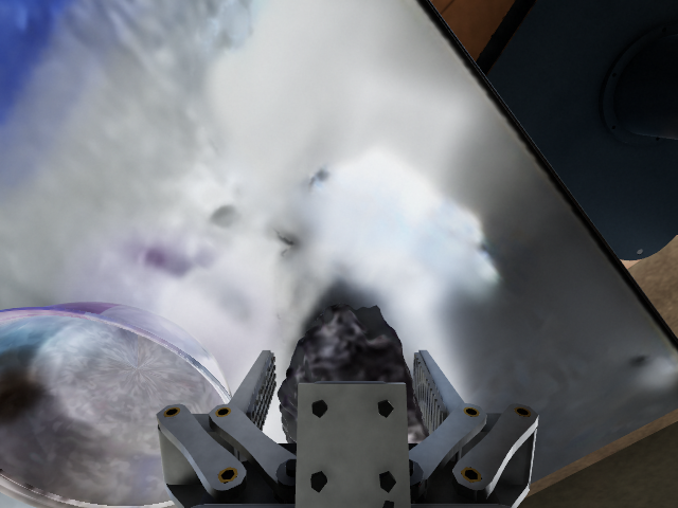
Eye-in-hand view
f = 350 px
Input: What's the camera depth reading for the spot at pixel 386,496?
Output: 3.3 inches
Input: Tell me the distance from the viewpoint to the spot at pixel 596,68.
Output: 23.6 inches
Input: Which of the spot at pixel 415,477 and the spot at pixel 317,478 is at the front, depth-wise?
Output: the spot at pixel 317,478
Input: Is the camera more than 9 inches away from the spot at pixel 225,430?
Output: nope
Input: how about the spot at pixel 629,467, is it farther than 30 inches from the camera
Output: yep
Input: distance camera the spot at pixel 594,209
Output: 27.6 inches
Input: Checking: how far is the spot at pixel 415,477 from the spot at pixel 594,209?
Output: 30.9 inches
